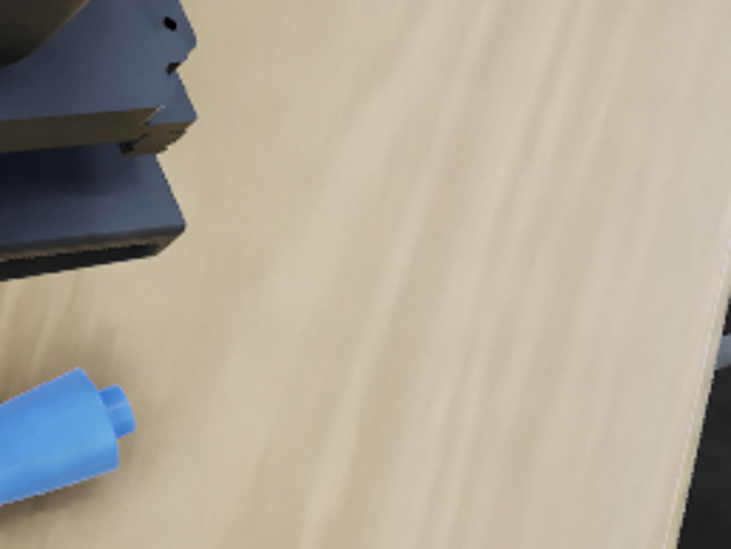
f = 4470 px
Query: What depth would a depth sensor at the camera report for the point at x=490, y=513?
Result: 78.2 cm.
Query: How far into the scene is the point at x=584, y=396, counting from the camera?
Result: 79.2 cm.
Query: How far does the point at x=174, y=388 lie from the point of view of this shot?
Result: 78.4 cm.
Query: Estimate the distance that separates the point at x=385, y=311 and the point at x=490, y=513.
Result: 4.1 cm.
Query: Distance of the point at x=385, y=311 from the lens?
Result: 79.3 cm.
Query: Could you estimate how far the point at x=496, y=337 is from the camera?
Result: 79.4 cm.
